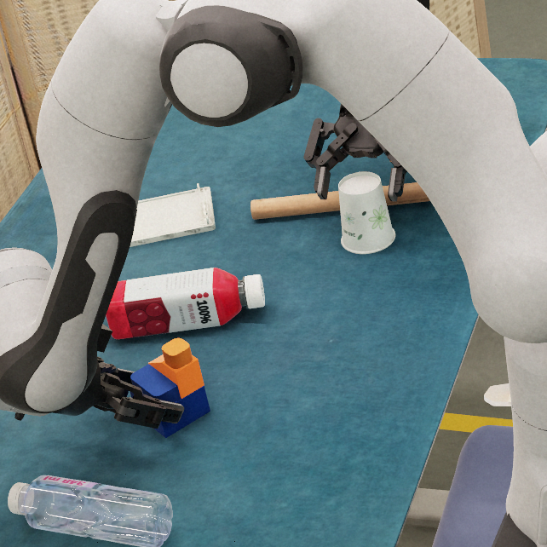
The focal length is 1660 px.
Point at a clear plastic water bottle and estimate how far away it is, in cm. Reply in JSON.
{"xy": [62, 512], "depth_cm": 174.8}
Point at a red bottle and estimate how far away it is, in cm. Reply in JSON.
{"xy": [199, 302], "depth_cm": 201.3}
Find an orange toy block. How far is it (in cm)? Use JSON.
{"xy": [173, 362], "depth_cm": 185.3}
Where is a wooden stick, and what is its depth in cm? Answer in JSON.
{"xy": [309, 205], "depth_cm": 219.1}
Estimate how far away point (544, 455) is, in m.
1.569
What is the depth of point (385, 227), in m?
2.102
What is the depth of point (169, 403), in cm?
184.5
